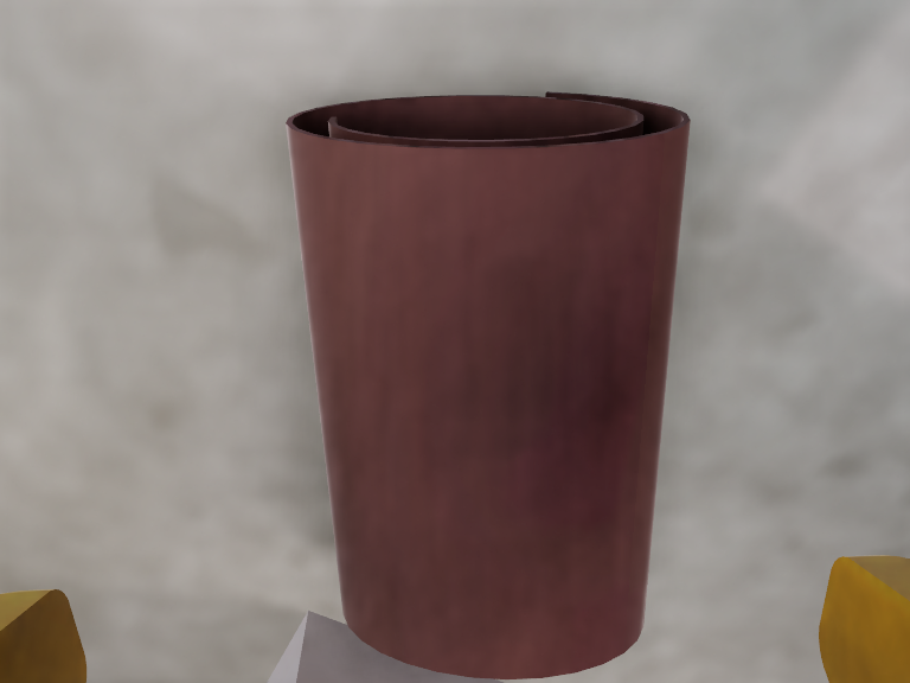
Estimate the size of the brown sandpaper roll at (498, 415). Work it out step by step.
True size: about 8.9 cm
Opposite edges: (487, 94), (507, 679)
Size in pixels = sqrt((507 - 487)^2 + (679 - 94)^2) = 585 px
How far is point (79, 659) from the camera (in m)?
0.097
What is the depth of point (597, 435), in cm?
12.2
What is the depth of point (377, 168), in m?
0.107
